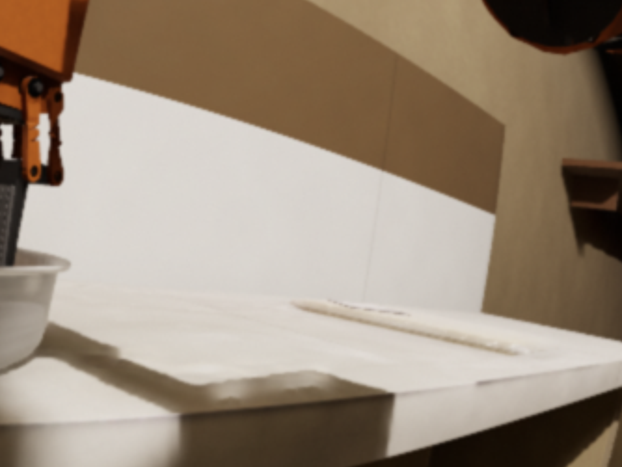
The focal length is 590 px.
As for the spot at x=414, y=25 and the spot at x=41, y=23, the farther away is the spot at x=414, y=25.
Of the spot at x=47, y=51 and the spot at x=330, y=306, nearest the camera position is the spot at x=47, y=51.
The spot at x=23, y=108 sits 259 mm from the camera.
Looking through the camera, the spot at x=421, y=28 is about 1315 mm away.
The actual distance between the spot at x=455, y=30 and the spot at x=41, y=23 is close to 1340 mm.
Along the camera's viewing axis, the spot at x=455, y=30 is 1425 mm out.
